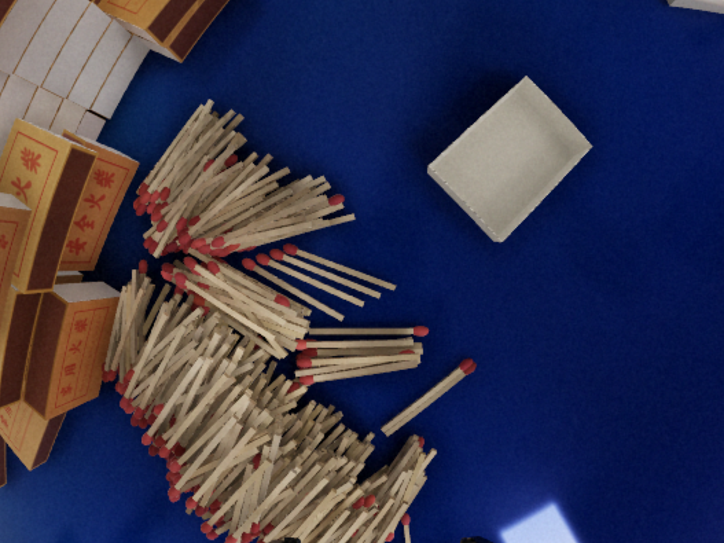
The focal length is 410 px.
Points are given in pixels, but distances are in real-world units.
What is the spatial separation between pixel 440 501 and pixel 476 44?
18.2 cm

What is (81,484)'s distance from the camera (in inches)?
6.00

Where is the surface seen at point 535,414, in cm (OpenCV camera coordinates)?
(6.7, 5.5, 14.1)

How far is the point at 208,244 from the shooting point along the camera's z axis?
0.14 metres

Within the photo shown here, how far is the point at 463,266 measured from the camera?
5.58 inches

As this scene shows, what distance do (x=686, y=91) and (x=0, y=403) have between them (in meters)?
0.31

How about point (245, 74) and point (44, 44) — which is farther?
point (245, 74)

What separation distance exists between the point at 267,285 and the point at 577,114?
0.14 meters

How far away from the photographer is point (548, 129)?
0.455ft

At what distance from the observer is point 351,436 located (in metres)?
0.14

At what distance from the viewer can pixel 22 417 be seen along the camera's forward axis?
138 millimetres

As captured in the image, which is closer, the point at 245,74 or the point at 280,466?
the point at 280,466

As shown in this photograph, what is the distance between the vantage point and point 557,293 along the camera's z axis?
0.460ft

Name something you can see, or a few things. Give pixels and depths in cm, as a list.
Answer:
- white matchbox tray [526,147]: 13.9 cm
- match [193,370]: 11.6 cm

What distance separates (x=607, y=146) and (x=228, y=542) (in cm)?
20.3

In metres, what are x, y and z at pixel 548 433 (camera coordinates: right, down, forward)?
(0.073, 0.064, 0.141)

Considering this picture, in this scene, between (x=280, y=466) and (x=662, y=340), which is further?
(x=662, y=340)

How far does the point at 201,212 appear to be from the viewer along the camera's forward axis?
0.14 meters
